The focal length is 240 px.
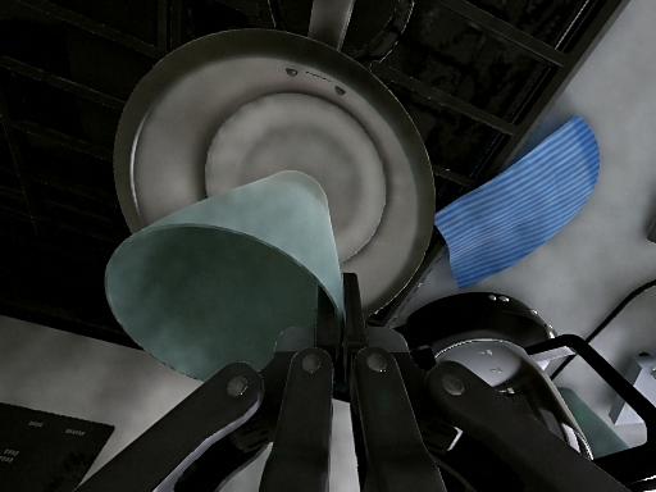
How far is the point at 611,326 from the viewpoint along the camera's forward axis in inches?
13.92

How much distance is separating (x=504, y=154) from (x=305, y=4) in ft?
0.686

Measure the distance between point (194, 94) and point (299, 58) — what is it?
68mm

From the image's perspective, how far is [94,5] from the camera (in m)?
0.202

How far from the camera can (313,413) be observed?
54 mm

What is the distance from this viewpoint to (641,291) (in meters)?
0.312

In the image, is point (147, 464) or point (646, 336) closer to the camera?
point (147, 464)

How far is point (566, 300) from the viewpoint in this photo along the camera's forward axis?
334mm

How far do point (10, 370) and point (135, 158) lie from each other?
24.9 centimetres

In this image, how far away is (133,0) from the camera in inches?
7.85

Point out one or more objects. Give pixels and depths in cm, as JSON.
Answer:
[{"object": "blue cloth", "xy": [488, 233], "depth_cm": 25.8}, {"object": "stove grates", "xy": [554, 59], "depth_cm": 17.9}]

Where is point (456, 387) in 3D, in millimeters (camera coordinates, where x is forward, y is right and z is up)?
(59, 31, -35)

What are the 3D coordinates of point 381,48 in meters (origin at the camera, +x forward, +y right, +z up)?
(0.229, 0.051, 0.188)

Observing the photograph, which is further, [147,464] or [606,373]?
[606,373]

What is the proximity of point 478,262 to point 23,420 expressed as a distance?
45.6 cm

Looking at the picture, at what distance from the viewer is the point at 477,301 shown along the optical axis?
31.1 centimetres

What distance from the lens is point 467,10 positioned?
0.551ft

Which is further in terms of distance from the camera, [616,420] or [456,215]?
[616,420]
